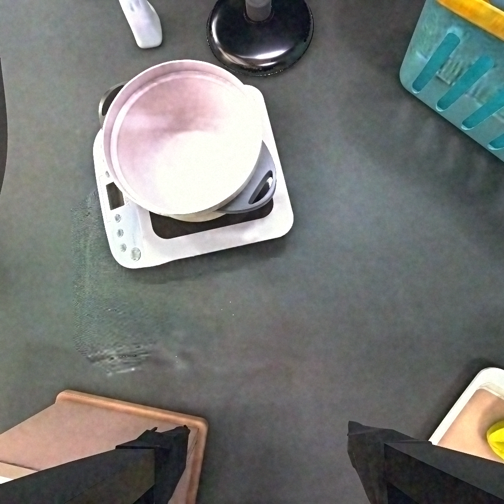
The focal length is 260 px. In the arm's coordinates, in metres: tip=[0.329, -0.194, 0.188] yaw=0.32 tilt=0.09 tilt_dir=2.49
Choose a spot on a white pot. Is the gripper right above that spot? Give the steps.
White pot: pixel (160, 123)
Where the gripper would land: (265, 347)
Offset right in the image ≈ -0.092 m
Offset up in the image ≈ 0.204 m
Image right, in the arm's axes = (cos(yaw), sin(yaw)) = (cos(0.32), sin(0.32)) = (0.949, 0.315)
Image up, in the arm's axes = (-sin(yaw), cos(yaw)) = (-0.315, 0.949)
Move = offset right × image right + offset up × image up = -0.092 × (0.949, 0.315) + 0.204 × (-0.315, 0.949) = (-0.152, 0.165) m
New position = tip + move = (0.329, -0.194) + (-0.152, 0.165) = (0.177, -0.029) m
Length of the move = √((-0.152)² + 0.165²) = 0.224 m
Lined up (within 0.02 m)? 0.224 ≥ 0.02, so no
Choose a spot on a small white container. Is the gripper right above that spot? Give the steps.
Small white container: pixel (144, 29)
Where the gripper would land: (265, 347)
Offset right in the image ≈ -0.126 m
Offset up in the image ≈ 0.331 m
Image right, in the arm's axes = (cos(yaw), sin(yaw)) = (cos(0.32), sin(0.32)) = (0.949, 0.315)
Image up, in the arm's axes = (-sin(yaw), cos(yaw)) = (-0.315, 0.949)
Move = offset right × image right + offset up × image up = -0.126 × (0.949, 0.315) + 0.331 × (-0.315, 0.949) = (-0.224, 0.274) m
New position = tip + move = (0.329, -0.194) + (-0.224, 0.274) = (0.105, 0.080) m
Length of the move = √((-0.224)² + 0.274²) = 0.354 m
Lined up (within 0.02 m)? 0.354 ≥ 0.02, so no
